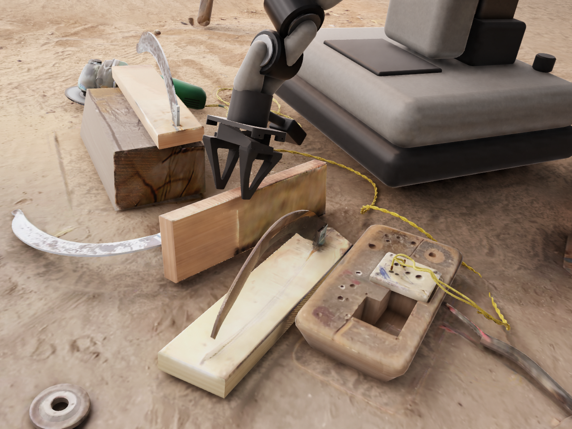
Which one is less deep in the scene, the reddish board at pixel (204,238) or the pale board at pixel (160,103)?
=> The reddish board
Where along the depth axis is the yellowish board at pixel (244,321), counting from the camera in inches?
=> 27.4 in
Say which is more distant from the camera: the spot at (161,362) or the spot at (462,62).
=> The spot at (462,62)
How far into the scene is the spot at (286,291), counting from the camera in inches?
=> 29.7 in
The spot at (472,4) or the spot at (209,224), farther from camera?
=> The spot at (472,4)
quick q: the spot at (406,182) under 20 in from the cam?
=> No
How far does the camera sit from the spot at (237,319) in inches?
=> 27.5 in
If I drew a straight line from the reddish board at pixel (204,238) to the pale board at pixel (160,103), how long would it be in inches?
=> 12.7 in
